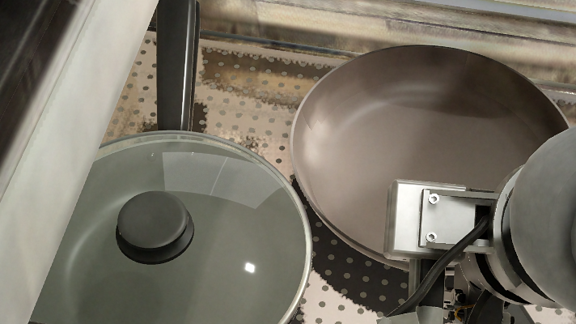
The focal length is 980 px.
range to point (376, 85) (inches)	35
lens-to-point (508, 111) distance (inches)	35
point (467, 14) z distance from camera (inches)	34
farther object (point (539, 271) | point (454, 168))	point (454, 168)
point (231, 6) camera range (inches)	36
